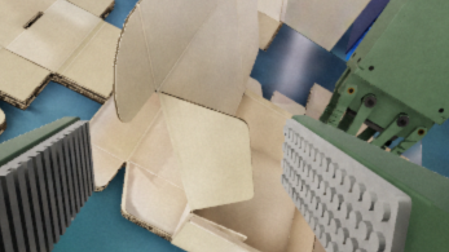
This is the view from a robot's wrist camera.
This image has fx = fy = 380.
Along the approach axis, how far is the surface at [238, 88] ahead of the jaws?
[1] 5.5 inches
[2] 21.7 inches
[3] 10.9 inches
3
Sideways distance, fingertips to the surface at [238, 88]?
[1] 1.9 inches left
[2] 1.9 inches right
2
